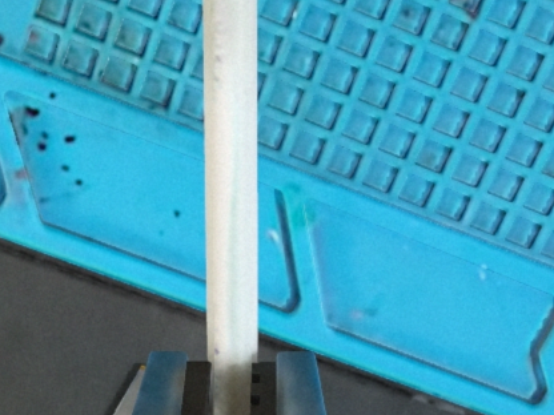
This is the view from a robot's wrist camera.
Could you estimate how far the spot at pixel [356, 262] is from the camera? Measure in cm. Answer in a sentence.
Answer:
It's roughly 25.2cm from the lens.
Could you estimate how far the spot at pixel [292, 226] is from the camera? Measure in cm. Answer in a sentence.
Answer:
It's roughly 24.7cm from the lens.
Could you estimate how far the spot at pixel [123, 305] is from the camera? Measure in cm. Answer in a sentence.
Answer:
It's roughly 26.2cm from the lens.
Could you estimate how far the spot at pixel [389, 337] is from the camera? Measure in cm. Answer in a sentence.
Answer:
It's roughly 25.9cm from the lens.
